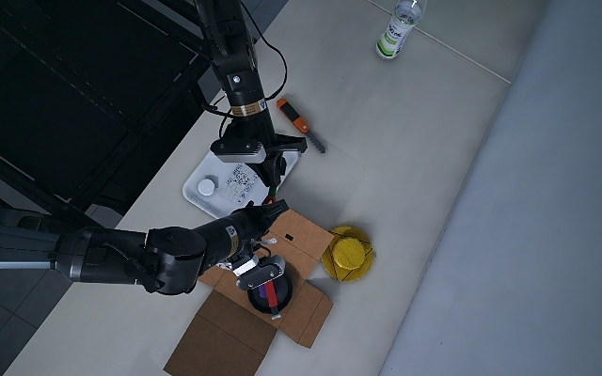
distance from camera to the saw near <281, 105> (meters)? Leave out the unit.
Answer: 0.740
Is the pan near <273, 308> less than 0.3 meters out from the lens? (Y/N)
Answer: N.
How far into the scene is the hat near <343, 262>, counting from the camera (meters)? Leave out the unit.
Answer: 0.649
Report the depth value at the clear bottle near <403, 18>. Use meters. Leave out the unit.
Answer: 0.676
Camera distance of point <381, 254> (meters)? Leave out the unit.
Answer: 0.704
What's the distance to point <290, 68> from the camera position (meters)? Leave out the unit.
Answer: 0.789
